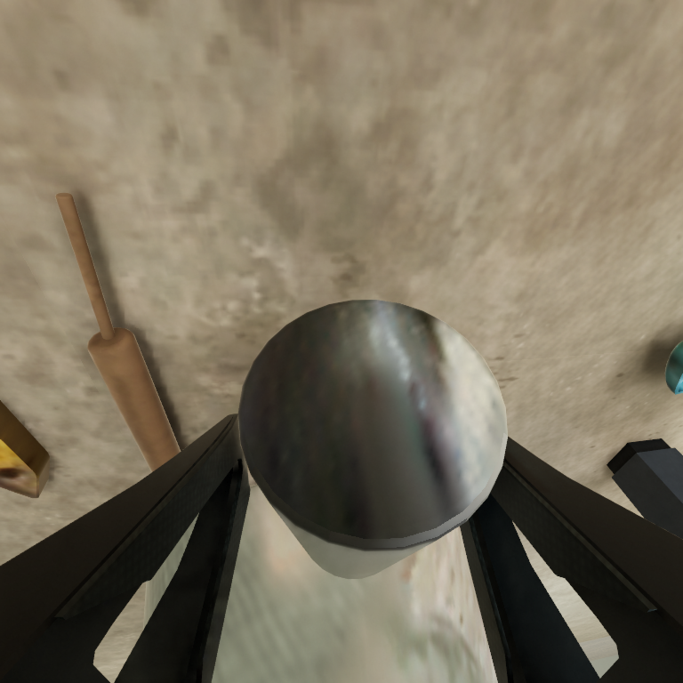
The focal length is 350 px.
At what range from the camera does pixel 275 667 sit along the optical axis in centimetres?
20.1

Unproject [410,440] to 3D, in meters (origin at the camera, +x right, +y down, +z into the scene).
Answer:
(0.012, 0.017, 0.062)

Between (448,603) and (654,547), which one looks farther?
(448,603)

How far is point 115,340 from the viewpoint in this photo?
15.6cm

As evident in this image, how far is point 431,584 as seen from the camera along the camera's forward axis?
24.5cm

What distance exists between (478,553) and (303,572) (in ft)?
0.623

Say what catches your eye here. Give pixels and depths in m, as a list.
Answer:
- grey cylinder (340,401): 0.066 m
- brown screwdriver (153,440): 0.193 m

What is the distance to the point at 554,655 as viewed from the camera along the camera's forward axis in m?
0.067

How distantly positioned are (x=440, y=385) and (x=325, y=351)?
0.079 ft

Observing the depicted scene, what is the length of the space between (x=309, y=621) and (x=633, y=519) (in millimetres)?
224

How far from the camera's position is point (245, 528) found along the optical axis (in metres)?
0.251

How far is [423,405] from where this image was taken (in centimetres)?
6.6

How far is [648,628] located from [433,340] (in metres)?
0.050

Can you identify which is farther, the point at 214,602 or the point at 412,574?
the point at 412,574

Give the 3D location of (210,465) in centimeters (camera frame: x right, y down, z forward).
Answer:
(-2.7, 2.6, 7.3)

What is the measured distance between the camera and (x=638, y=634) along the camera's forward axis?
0.040 metres

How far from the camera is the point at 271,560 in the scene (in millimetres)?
235

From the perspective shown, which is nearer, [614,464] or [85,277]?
[85,277]
